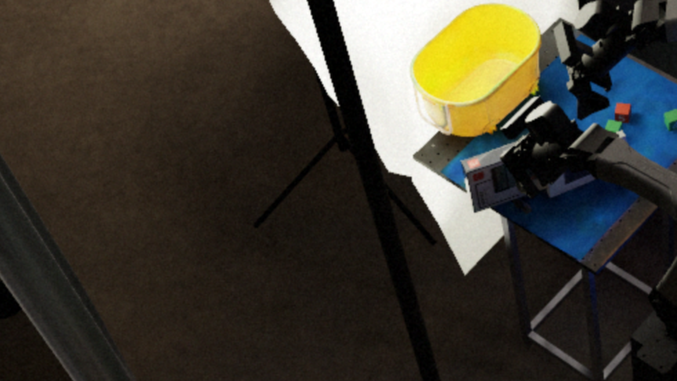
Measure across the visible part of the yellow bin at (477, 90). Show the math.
Actual span ≈ 22.9 cm
Opposite edges: (442, 30), (513, 107)
Apparent span = sqrt((513 - 442)^2 + (107 - 30)^2) = 105 px
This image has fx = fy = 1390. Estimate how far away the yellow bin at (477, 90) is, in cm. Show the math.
Depth = focal length * actual span / apparent span = 1390 * 22.9 / 105 = 303.2 cm
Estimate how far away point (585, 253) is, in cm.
276.9
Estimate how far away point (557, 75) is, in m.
3.058
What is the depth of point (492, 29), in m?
3.078
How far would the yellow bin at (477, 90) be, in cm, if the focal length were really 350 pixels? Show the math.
Depth = focal length * actual span / apparent span = 350 * 22.9 / 105 = 76.3 cm
